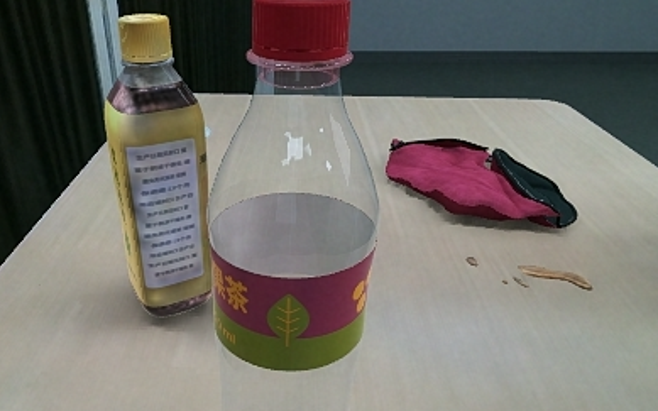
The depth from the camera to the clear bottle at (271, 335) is 6.9 in.
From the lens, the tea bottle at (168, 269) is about 13.4 in away.
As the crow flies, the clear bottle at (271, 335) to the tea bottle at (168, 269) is 7.4 in.
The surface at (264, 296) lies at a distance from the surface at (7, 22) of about 28.8 in.
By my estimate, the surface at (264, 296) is 6.6 in from the camera.
